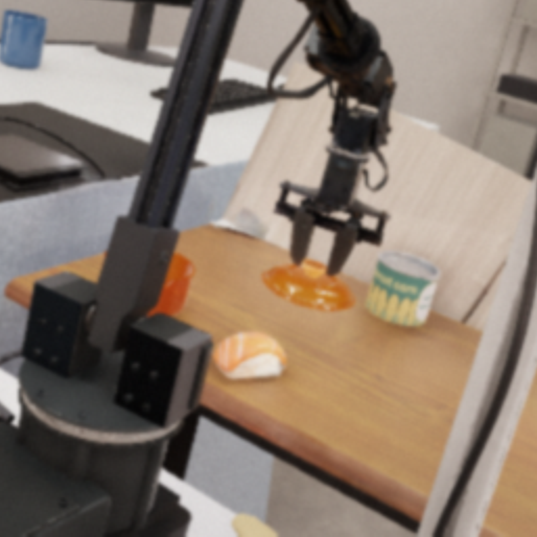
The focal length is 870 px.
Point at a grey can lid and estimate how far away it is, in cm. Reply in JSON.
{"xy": [418, 264], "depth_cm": 93.1}
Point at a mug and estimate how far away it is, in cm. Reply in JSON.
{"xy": [26, 38], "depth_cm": 161.0}
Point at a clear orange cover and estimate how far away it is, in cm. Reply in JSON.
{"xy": [329, 291], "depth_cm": 76.0}
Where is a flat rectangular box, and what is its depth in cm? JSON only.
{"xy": [32, 168], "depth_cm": 101.1}
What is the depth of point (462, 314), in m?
0.936
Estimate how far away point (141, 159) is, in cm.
121.0
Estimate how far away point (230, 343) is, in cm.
70.7
